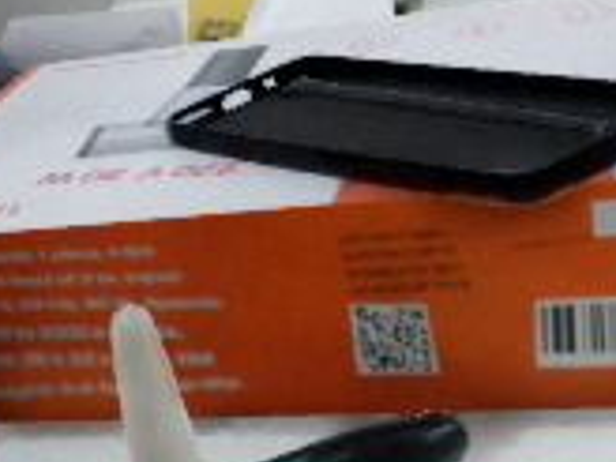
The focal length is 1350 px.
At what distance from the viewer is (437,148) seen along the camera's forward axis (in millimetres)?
440

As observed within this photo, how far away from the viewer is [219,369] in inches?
17.60

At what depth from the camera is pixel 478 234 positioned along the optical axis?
16.14 inches

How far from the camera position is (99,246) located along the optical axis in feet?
1.434

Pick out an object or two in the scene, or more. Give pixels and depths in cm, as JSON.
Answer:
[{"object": "black phone case", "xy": [535, 159], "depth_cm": 41.7}]

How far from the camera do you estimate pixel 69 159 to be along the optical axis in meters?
0.503

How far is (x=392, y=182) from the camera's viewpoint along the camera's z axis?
414mm

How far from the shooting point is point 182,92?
562mm

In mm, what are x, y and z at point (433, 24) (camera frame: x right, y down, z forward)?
(53, -88, 587)

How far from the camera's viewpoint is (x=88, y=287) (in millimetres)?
444

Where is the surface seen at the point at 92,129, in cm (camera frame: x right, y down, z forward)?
(-8.6, -4.1, 53.5)

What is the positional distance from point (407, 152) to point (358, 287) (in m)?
0.049

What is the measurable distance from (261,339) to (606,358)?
0.104m
